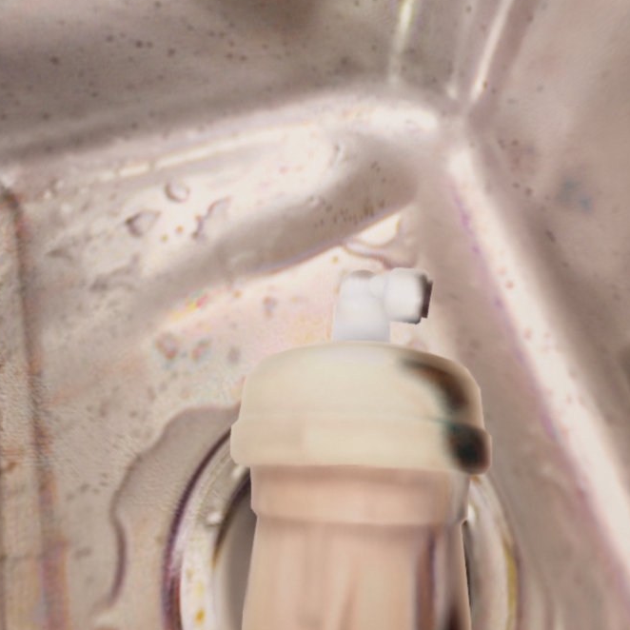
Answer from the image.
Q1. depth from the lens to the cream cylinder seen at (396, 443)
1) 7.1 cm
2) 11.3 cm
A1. 2

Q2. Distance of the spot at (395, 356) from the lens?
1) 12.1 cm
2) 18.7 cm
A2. 1

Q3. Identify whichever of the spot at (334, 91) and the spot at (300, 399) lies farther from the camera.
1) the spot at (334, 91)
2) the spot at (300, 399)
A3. 1

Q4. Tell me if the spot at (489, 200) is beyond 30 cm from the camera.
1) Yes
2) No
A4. 2

